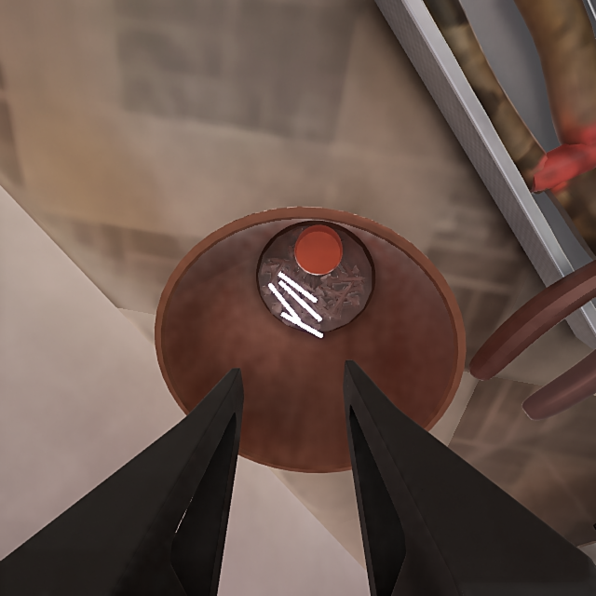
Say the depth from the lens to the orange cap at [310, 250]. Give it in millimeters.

190 millimeters

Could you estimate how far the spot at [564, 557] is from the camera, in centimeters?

4.2 centimeters

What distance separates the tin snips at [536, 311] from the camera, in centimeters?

17.1 centimeters

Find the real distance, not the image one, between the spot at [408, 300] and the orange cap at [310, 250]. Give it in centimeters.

6.2 centimeters

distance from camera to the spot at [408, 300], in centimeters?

16.5 centimeters

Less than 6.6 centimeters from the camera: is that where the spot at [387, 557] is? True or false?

false

